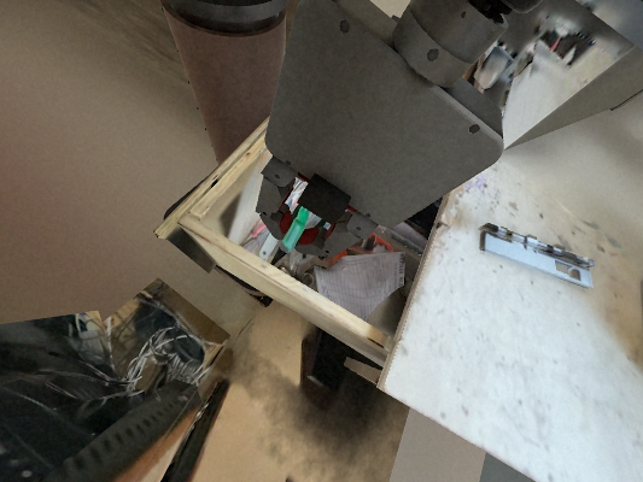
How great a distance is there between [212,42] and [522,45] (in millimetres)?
374

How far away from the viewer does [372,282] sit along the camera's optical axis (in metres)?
0.40

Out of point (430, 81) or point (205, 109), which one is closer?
point (430, 81)

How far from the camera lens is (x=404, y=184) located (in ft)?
0.58

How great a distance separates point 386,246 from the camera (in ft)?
1.37

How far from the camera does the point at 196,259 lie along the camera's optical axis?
31.9 cm

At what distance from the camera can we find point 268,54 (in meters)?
0.31

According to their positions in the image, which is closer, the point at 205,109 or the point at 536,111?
the point at 536,111

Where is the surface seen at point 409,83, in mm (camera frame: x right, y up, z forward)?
(48, 86, 126)

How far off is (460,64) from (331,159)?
0.313 feet

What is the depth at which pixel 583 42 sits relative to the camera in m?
0.24

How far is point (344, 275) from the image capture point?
390 millimetres

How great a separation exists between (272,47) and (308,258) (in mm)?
313

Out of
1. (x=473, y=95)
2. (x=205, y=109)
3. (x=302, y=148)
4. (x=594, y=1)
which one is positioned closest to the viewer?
(x=473, y=95)

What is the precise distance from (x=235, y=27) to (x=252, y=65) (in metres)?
0.04

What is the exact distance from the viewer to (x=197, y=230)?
236 mm

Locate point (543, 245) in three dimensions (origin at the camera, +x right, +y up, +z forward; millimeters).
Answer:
(273, -6, 287)

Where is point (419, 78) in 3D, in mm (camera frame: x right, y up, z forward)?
(52, 87, 123)

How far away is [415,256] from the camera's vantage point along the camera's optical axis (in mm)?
435

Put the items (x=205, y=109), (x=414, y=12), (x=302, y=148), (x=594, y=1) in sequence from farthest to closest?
(x=205, y=109) > (x=594, y=1) > (x=302, y=148) > (x=414, y=12)

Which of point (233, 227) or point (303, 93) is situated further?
point (233, 227)

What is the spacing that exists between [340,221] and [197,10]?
0.909 feet
